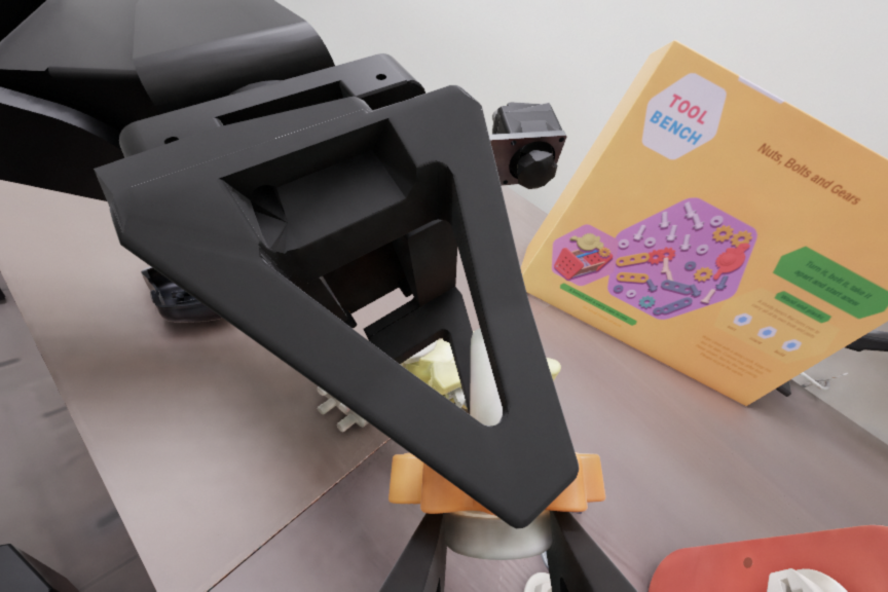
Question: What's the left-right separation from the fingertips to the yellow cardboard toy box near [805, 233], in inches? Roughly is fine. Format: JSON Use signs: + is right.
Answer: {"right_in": 14}

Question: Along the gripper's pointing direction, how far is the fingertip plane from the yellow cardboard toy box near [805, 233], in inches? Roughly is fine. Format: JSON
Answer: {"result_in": 11}

